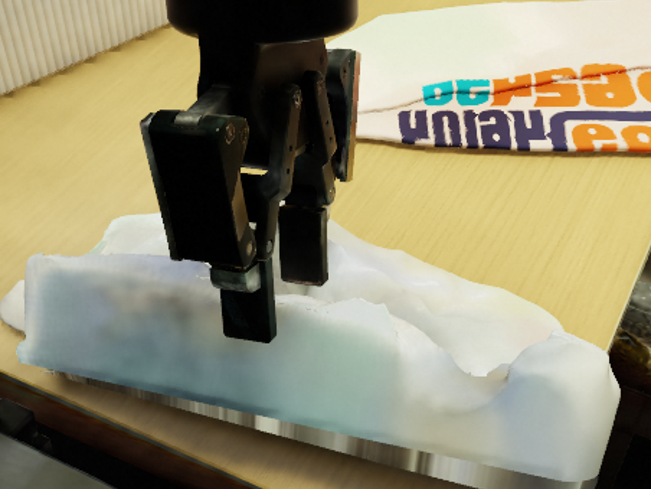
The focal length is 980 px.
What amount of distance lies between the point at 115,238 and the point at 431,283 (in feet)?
0.569

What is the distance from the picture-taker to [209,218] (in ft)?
1.178

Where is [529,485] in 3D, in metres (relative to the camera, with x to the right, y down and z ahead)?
(0.096, 0.113, 0.450)

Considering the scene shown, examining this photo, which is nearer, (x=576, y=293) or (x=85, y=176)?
(x=576, y=293)

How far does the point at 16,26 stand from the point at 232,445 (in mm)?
339

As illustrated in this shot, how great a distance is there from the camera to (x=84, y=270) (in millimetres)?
495

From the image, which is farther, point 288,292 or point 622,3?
point 622,3

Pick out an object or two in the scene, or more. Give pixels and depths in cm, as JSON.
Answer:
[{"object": "beige cloth", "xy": [632, 68], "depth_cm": 70.6}]

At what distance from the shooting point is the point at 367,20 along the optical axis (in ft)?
2.517

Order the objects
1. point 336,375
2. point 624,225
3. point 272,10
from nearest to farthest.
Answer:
point 272,10 < point 336,375 < point 624,225

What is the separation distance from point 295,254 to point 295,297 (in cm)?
2.0

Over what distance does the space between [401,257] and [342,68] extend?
12.5 cm

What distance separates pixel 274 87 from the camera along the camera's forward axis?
15.01 inches

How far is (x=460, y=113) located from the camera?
2.205 feet

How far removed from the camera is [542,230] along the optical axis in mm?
601

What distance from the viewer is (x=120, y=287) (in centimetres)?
48.7

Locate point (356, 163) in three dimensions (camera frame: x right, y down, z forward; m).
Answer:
(0.021, -0.053, 0.645)

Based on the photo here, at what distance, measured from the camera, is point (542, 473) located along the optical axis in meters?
0.399
